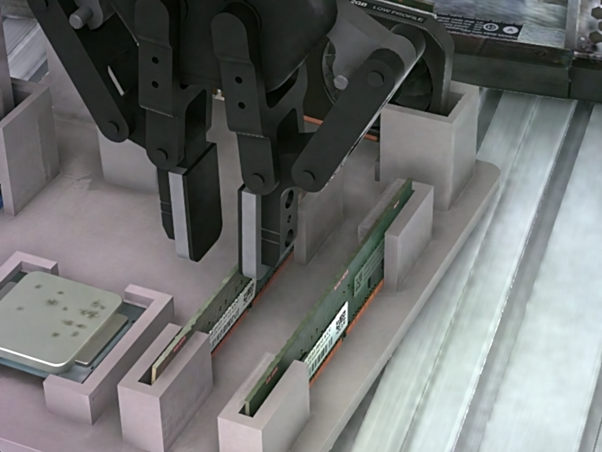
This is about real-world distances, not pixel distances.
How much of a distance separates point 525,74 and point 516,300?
0.13 meters

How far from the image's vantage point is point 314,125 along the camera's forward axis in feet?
2.32

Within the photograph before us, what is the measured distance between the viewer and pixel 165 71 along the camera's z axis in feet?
1.74

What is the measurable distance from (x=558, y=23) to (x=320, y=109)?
142mm

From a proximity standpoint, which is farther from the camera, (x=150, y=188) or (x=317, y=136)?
(x=150, y=188)

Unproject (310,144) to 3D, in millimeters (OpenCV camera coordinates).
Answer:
(3, -25, 527)

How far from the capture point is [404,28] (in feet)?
1.68

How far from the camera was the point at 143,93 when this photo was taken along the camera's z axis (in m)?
0.54

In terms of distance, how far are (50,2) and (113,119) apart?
0.04 meters

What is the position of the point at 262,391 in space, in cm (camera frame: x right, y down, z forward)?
(-1.2, 5.2, 53.0)

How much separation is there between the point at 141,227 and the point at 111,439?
11.9 cm

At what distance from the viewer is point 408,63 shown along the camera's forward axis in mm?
507

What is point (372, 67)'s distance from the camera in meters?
0.50

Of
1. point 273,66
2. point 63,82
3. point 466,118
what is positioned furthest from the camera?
point 63,82

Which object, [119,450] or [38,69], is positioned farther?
[38,69]

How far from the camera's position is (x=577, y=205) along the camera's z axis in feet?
2.19

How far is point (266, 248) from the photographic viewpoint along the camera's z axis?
1.856 feet

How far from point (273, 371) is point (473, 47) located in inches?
9.69

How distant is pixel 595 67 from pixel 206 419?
0.26 meters

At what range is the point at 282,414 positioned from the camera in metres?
0.53

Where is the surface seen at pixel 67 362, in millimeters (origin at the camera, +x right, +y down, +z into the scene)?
(-78, 45, 560)

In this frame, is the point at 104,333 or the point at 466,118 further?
the point at 466,118

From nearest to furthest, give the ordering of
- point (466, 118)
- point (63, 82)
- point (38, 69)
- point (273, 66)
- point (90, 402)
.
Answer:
point (273, 66) < point (90, 402) < point (466, 118) < point (63, 82) < point (38, 69)
